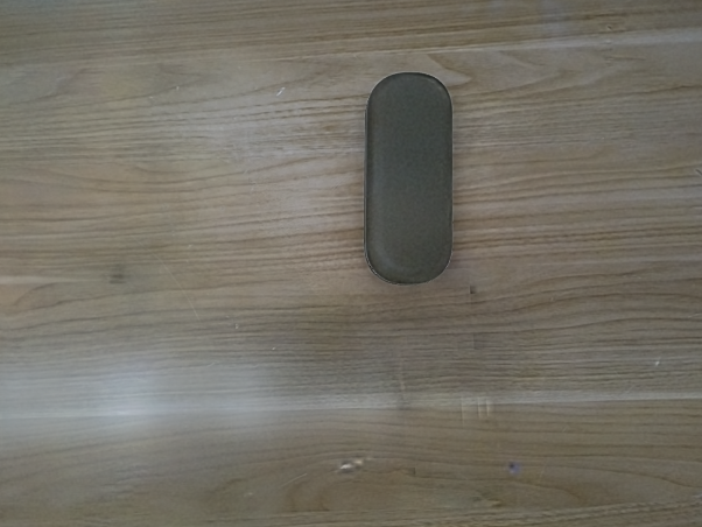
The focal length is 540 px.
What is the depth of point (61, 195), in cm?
43.0
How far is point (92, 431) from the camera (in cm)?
41.9
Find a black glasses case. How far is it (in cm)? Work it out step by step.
Location: (402, 231)
Opposite edges: (408, 72), (408, 285)
Size in the image = 285 - 72 = 213 px
Actual size ~ 15.7 cm
Depth = focal length * actual size / size in the image = 540 * 15.7 / 213 = 39.8 cm
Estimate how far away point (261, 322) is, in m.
0.421
